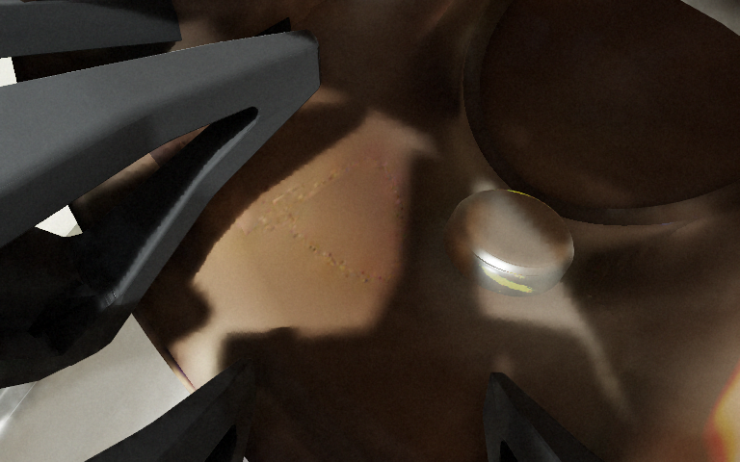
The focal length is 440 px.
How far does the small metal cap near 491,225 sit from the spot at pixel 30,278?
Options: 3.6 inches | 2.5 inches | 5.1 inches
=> 5.1 inches
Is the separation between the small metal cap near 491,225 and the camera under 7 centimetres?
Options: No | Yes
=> No
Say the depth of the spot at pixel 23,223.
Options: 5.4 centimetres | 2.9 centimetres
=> 5.4 centimetres
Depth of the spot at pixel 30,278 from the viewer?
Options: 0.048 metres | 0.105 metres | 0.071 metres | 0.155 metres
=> 0.071 metres
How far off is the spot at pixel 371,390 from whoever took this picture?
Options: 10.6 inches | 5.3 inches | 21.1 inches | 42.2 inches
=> 5.3 inches
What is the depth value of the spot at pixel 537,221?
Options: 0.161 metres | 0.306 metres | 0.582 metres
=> 0.161 metres
